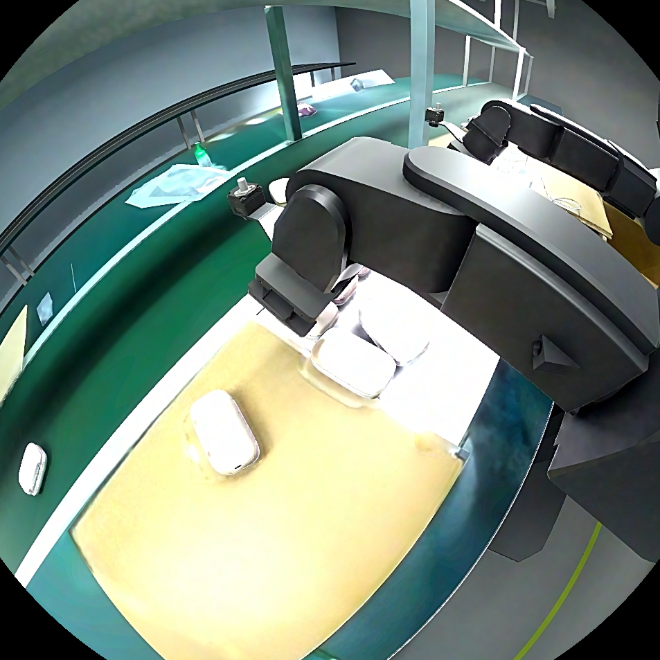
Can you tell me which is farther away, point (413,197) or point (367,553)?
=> point (367,553)
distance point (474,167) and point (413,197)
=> ~3.8 cm
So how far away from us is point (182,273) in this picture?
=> ~47.4 cm
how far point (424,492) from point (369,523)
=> ~6.6 cm
